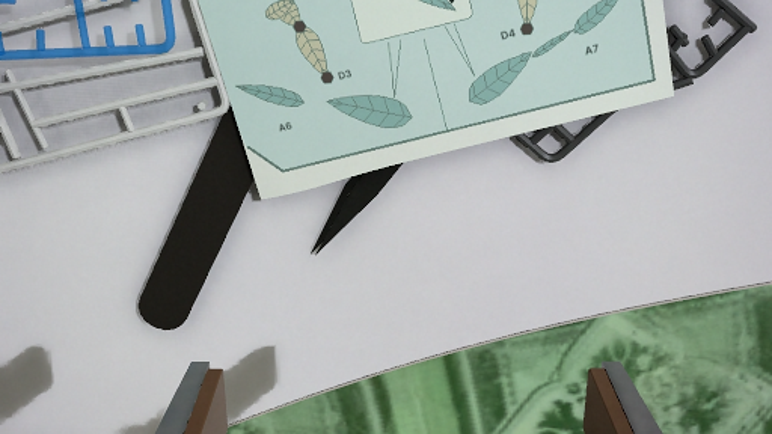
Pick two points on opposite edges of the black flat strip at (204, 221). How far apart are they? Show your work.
Physical size: about 1.9 cm
Endpoints: (179, 210), (227, 232)
Apparent size = sqrt((227 - 179)^2 + (232 - 210)^2) = 53 px
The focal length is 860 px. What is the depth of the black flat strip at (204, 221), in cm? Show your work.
Distance from the camera = focal length * physical size / apparent size = 860 * 1.9 / 53 = 30.8 cm
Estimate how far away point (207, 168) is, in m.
0.30
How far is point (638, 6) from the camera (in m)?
0.28
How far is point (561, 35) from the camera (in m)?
0.28
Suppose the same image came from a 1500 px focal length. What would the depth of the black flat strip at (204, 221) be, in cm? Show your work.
Distance from the camera = focal length * physical size / apparent size = 1500 * 1.9 / 53 = 53.8 cm
